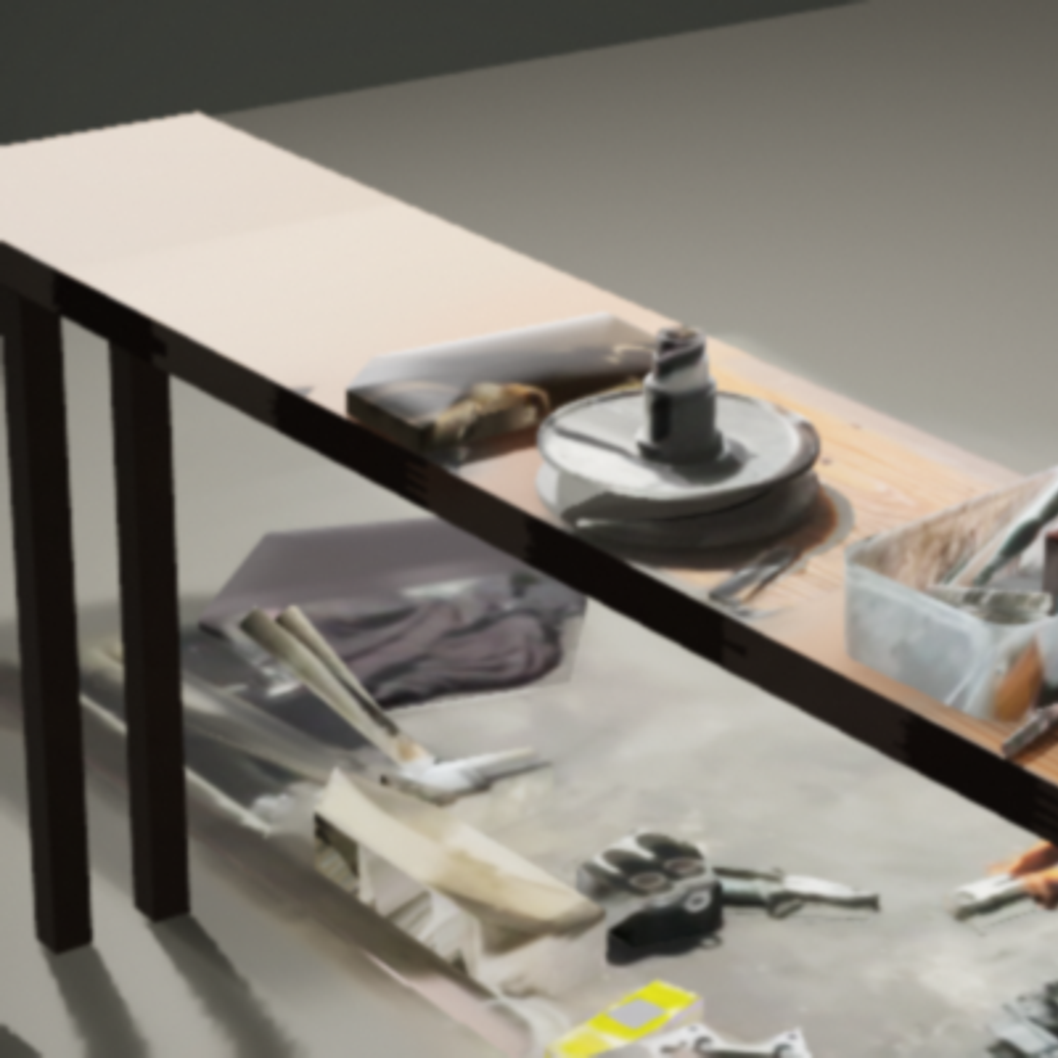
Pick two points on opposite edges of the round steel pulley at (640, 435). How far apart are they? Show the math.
Physical size ~ 14.9 cm
Endpoints: (537, 435), (819, 435)
Apparent size = 819 - 537 = 282 px
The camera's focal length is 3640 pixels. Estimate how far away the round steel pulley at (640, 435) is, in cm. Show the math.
Depth = focal length * physical size / apparent size = 3640 * 14.9 / 282 = 192.3 cm
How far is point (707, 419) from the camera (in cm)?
190.2
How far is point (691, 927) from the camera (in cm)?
268.0
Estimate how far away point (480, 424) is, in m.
1.979
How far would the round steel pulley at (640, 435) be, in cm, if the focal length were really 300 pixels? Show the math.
Depth = focal length * physical size / apparent size = 300 * 14.9 / 282 = 15.9 cm
